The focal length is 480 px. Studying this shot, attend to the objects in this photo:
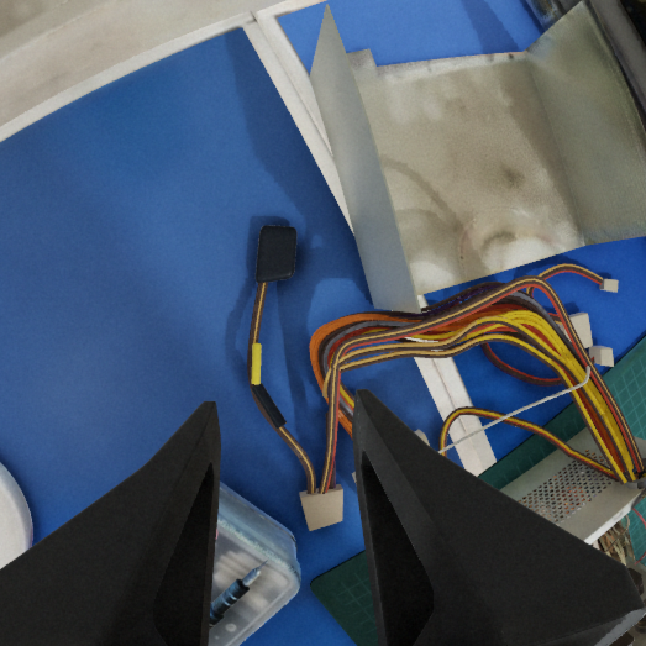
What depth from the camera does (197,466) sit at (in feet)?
0.28

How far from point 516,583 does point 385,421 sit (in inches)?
1.91

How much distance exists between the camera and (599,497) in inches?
8.33

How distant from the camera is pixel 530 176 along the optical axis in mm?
264

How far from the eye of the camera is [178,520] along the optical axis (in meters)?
0.07

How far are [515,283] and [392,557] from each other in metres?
0.14

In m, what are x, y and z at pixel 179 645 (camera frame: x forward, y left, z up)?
(0.078, 0.028, -0.065)

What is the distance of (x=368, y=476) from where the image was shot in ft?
0.33

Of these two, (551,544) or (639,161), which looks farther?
(639,161)

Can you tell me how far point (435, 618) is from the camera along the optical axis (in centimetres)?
5.5

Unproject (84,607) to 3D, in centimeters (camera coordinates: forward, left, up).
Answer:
(4.1, 2.6, -3.1)

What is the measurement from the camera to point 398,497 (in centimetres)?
7.4

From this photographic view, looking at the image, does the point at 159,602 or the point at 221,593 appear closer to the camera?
the point at 159,602

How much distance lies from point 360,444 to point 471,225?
191 mm

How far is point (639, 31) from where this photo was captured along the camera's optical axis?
0.22m

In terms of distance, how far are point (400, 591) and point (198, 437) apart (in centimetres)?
5.1

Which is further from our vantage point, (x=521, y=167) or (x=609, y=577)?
(x=521, y=167)

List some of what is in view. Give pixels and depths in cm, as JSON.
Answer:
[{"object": "precision screwdriver", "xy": [224, 600], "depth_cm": 19.6}, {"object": "bent grey metal cover", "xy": [447, 158], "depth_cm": 25.6}]
